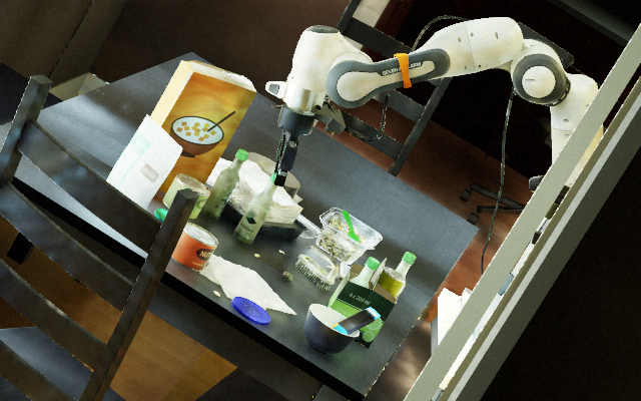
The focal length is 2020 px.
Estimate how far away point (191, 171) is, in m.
4.469
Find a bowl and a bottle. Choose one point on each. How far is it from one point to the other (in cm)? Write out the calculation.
Bowl: at (314, 327), depth ≈ 402.6 cm
Bottle: at (226, 180), depth ≈ 443.4 cm
Gap in the image plane ≈ 35.3 cm
Depth gap = 443.4 - 402.6 = 40.8 cm
Straight-line distance = √(gap in the image plane² + depth gap²) = √(35.3² + 40.8²) = 54.0 cm
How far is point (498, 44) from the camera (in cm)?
425.1
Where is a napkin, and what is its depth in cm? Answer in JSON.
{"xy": [236, 285], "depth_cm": 413.8}
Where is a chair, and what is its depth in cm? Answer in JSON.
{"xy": [42, 360], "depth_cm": 403.9}
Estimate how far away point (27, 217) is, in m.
3.642
